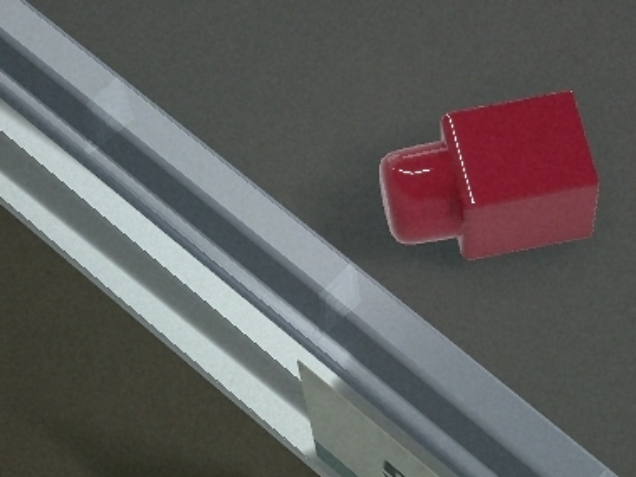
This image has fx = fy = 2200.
Is point (19, 259) out past 10in from the camera? Answer yes or no.
Answer: Yes.
How far away does the red block at pixel (484, 188) sit from the point where this was shot? Use inches.
Answer: Approximately 24in.
Depth of point (306, 387) from the viewer? Use inches.
Answer: Approximately 21in.
Less than 15in from the camera: is that where point (559, 157) is? Answer yes or no.
Answer: No.
Can you estimate how far the red block at pixel (484, 188) is from point (9, 345)? Use inches.
Answer: Approximately 6in.
